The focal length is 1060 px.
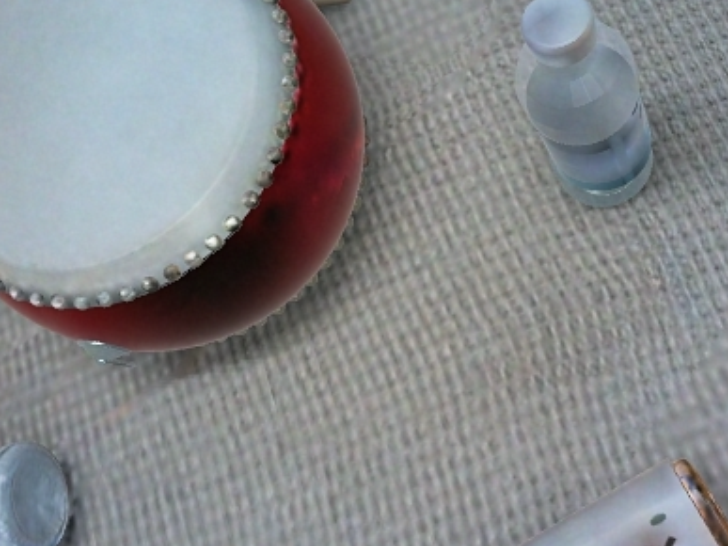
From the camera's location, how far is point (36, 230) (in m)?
0.542

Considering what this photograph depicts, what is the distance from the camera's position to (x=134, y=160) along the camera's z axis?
53.5 cm

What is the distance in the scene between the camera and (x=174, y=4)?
0.555m

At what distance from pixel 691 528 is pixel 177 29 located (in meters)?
0.348

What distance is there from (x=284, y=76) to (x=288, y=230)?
7.8 centimetres

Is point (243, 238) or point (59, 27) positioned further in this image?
point (59, 27)

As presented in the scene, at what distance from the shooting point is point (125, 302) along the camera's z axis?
53.4 cm

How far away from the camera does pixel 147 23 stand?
557 millimetres

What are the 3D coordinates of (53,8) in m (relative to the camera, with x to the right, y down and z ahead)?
(-0.168, -0.143, 0.580)

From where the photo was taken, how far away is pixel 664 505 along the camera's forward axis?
18.59 inches

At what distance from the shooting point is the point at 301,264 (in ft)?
1.861

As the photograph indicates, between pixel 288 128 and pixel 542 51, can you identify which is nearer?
pixel 542 51

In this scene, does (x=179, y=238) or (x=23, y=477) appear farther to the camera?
(x=23, y=477)

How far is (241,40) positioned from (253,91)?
3.0 centimetres

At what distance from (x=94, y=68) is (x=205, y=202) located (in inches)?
4.17

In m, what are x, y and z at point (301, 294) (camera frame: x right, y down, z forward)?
(-0.036, 0.012, 0.616)

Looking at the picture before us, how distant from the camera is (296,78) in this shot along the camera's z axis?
0.536 meters
